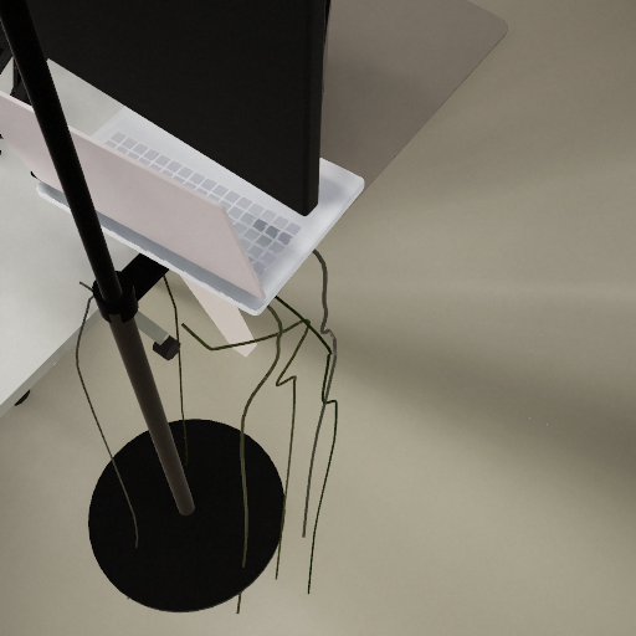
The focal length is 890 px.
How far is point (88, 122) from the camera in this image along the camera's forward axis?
1384mm

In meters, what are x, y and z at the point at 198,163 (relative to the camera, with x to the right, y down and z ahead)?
(-0.157, -0.203, 1.163)

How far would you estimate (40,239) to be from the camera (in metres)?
1.27

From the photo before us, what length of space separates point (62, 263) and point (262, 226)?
32.9 centimetres

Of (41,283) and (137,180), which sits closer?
(137,180)

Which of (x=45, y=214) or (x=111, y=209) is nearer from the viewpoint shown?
(x=111, y=209)

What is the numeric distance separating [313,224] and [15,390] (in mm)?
446

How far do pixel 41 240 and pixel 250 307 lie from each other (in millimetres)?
406

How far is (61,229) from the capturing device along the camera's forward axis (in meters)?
1.28

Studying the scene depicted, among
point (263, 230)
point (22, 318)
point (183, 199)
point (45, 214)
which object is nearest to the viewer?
point (183, 199)

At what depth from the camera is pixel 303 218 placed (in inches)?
44.05

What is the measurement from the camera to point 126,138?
46.57 inches

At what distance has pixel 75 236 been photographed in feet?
4.19

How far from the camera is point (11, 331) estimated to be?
1200mm

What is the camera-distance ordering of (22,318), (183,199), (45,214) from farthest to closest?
(45,214) > (22,318) > (183,199)

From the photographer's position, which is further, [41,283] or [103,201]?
[41,283]

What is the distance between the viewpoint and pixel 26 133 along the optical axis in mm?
960

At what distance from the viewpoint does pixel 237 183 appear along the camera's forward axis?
1147 mm

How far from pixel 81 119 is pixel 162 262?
0.43m

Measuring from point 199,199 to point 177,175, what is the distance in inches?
13.39

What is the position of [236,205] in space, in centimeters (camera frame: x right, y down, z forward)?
(-10.3, -14.3, 112.6)

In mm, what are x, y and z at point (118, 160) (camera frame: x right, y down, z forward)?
(-193, -152, 859)

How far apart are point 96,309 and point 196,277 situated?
22.7cm
